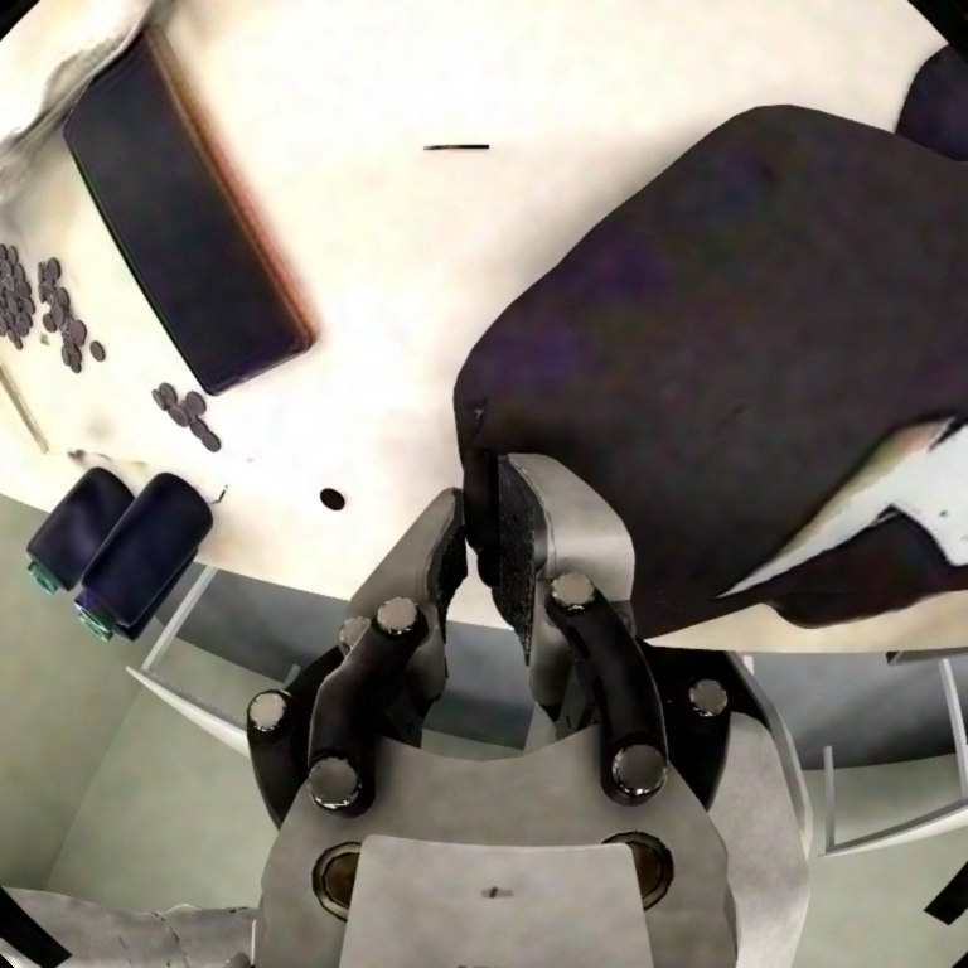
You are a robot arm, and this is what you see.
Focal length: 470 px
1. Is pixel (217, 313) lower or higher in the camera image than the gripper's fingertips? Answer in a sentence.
In the camera image, pixel (217, 313) appears higher than the gripper's fingertips.
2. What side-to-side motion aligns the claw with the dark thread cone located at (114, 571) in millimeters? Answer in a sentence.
Lining my fingers up with the dark thread cone located at (114, 571) takes a sideways move of 219mm left.
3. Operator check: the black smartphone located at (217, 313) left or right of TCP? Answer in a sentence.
With respect to the fingers, the black smartphone is located on the left.
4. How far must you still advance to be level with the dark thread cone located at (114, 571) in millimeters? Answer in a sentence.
Counting only the direction the gripper points, the dark thread cone located at (114, 571) is ahead of the jaw tips by 33mm.
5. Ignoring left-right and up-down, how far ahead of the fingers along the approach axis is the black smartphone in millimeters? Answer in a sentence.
Along the tool axis, the black smartphone sits beyond the tool tip by 73mm.
